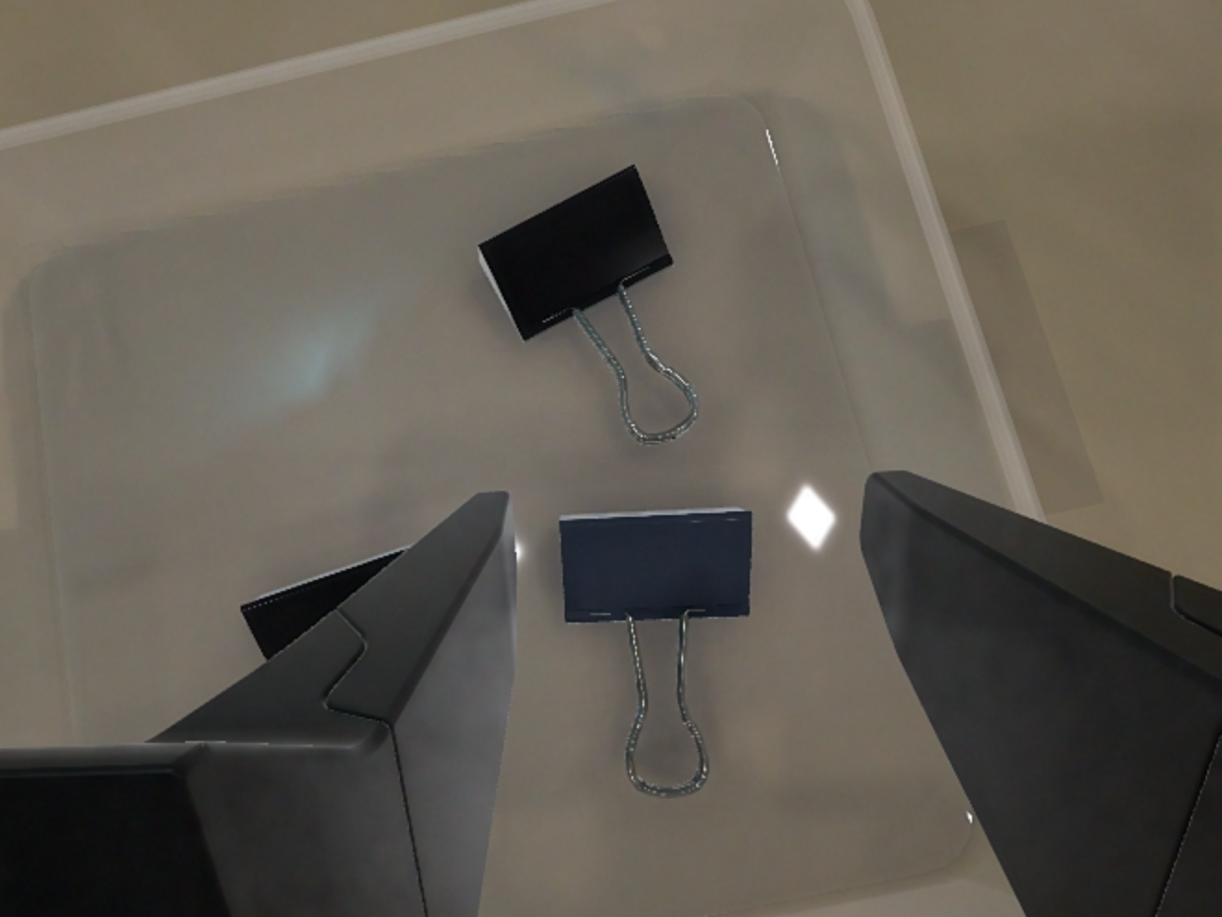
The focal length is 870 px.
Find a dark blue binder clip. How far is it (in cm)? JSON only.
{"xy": [643, 558], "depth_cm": 14.8}
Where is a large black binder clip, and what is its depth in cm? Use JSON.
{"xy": [602, 258], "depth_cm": 16.2}
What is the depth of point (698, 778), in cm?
14.5
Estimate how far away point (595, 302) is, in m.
0.16
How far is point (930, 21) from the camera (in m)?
0.18
